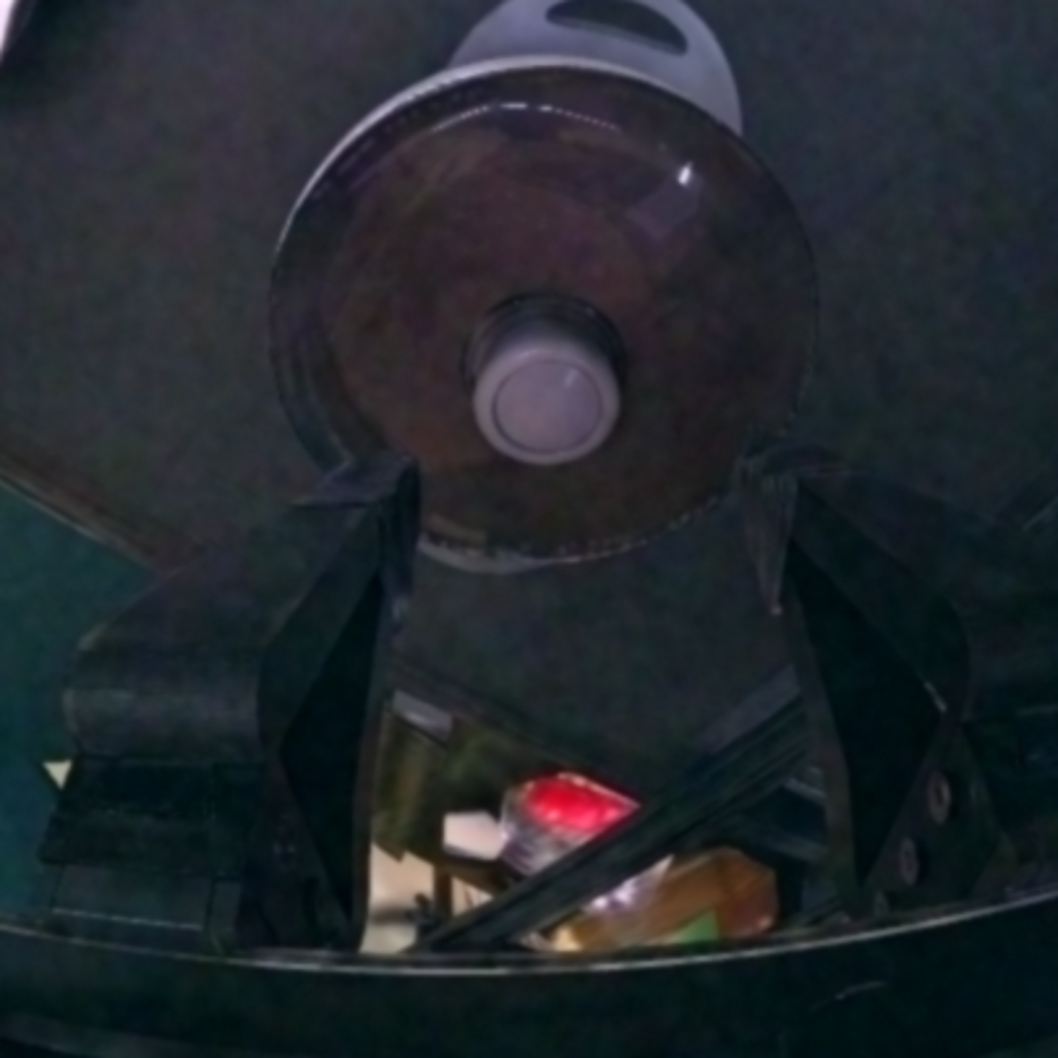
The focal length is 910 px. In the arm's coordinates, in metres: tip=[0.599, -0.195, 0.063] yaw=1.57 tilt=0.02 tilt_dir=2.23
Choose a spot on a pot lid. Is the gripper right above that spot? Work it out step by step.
Pot lid: pixel (591, 416)
Going straight down, the gripper lands at: (570, 406)
Error right in the image ≈ 0.004 m
Error up in the image ≈ -0.003 m
Image right, in the arm's axes = (cos(yaw), sin(yaw)) = (cos(1.57), sin(1.57)) = (0.001, 1.000)
Image up, in the arm's axes = (-sin(yaw), cos(yaw)) = (-1.000, 0.001)
Move = error right × image right + error up × image up = 0.004 × (0.001, 1.000) + (-0.003) × (-1.000, 0.001) = (0.003, 0.004) m
Target = tip + move = (0.599, -0.195) + (0.003, 0.004) = (0.602, -0.191) m
Length of the move = √(0.003² + 0.004²) = 0.005 m
Lined up (within 0.02 m)? 0.005 < 0.02, so yes
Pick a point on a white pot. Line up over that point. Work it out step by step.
White pot: pixel (688, 77)
Going straight down, the gripper lands at: (570, 406)
Error right in the image ≈ 0.027 m
Error up in the image ≈ 0.051 m
Image right, in the arm's axes = (cos(yaw), sin(yaw)) = (cos(1.57), sin(1.57)) = (0.001, 1.000)
Image up, in the arm's axes = (-sin(yaw), cos(yaw)) = (-1.000, 0.001)
Move = error right × image right + error up × image up = 0.027 × (0.001, 1.000) + 0.051 × (-1.000, 0.001) = (-0.051, 0.027) m
Target = tip + move = (0.599, -0.195) + (-0.051, 0.027) = (0.548, -0.168) m
Length of the move = √((-0.051)² + 0.027²) = 0.058 m
Lined up to begin with (within 0.02 m)? 0.058 ≥ 0.02, so no
